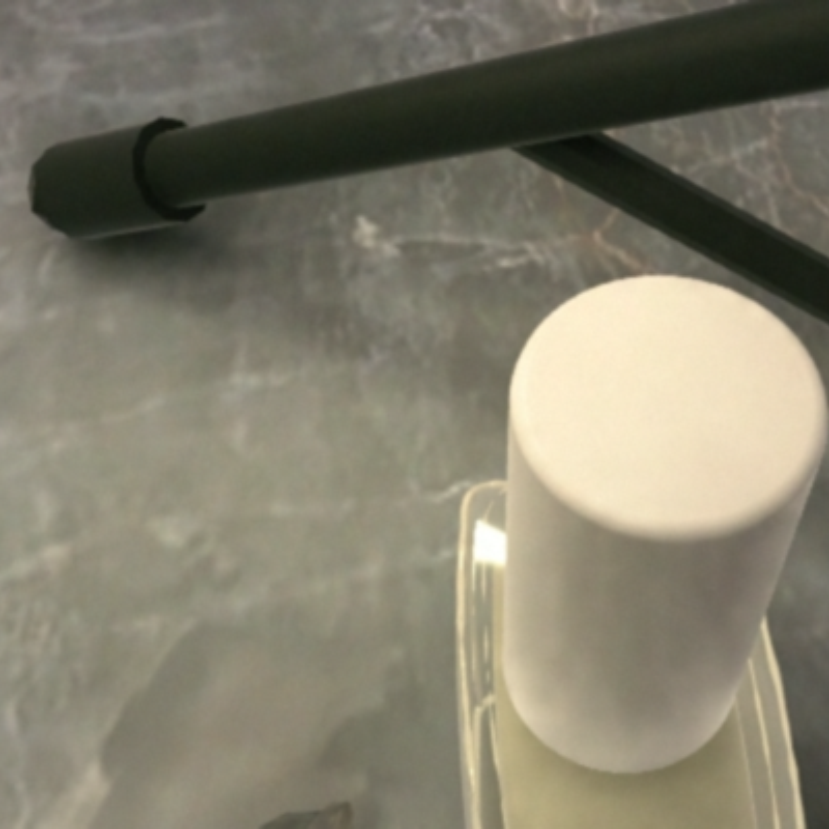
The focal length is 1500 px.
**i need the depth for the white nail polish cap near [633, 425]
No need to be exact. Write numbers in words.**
three inches

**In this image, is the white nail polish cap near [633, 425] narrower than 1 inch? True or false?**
true

